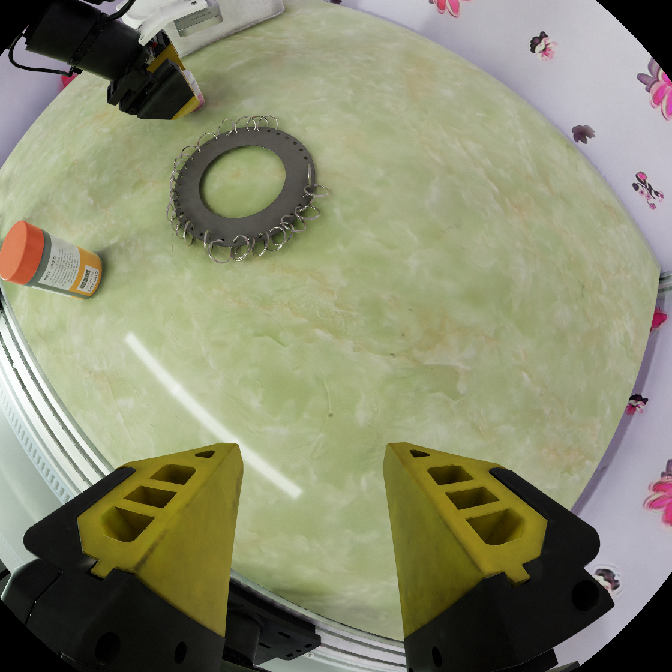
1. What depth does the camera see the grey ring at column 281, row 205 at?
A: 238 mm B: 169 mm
A
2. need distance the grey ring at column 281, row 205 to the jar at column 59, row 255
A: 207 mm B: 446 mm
A
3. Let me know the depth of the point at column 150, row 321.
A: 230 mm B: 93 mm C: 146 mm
A
